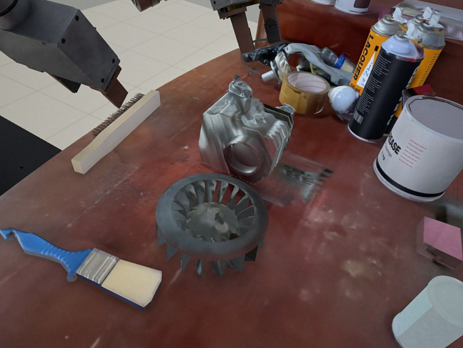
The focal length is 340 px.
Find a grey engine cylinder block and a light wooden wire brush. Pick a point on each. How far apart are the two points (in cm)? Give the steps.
Grey engine cylinder block: at (264, 128), depth ≈ 46.1 cm
Light wooden wire brush: at (87, 160), depth ≈ 47.9 cm
Offset in the image plane ≈ 25.1 cm
Depth offset = 47.9 - 46.1 = 1.8 cm
Distance = √(offset in the image plane² + depth offset²) = √(25.1² + 1.8²) = 25.2 cm
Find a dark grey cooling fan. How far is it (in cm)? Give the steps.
Position in the image: (239, 233)
Edges: (156, 227), (268, 224)
Span in pixels = √((268 - 156)² + (227 - 224)²) = 112 px
Physical span ≈ 13.1 cm
Distance from the camera = focal length × physical span / span in pixels = 340 × 13.1 / 112 = 39.8 cm
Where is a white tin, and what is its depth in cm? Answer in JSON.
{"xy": [406, 156], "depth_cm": 50.2}
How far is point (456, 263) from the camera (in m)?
0.434
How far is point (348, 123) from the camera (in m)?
0.668
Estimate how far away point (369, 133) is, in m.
0.625
